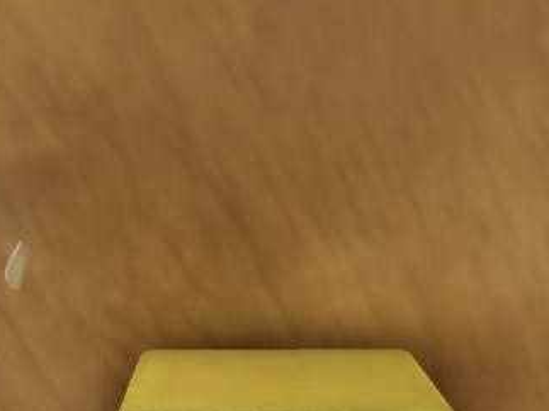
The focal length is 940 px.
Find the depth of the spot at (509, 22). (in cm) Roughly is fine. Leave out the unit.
13
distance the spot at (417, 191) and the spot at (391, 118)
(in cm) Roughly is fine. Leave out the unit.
1
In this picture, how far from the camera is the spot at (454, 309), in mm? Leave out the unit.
131
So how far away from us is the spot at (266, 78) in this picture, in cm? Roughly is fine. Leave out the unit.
13
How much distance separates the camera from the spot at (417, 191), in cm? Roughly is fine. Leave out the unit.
13
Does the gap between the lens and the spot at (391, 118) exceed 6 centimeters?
yes
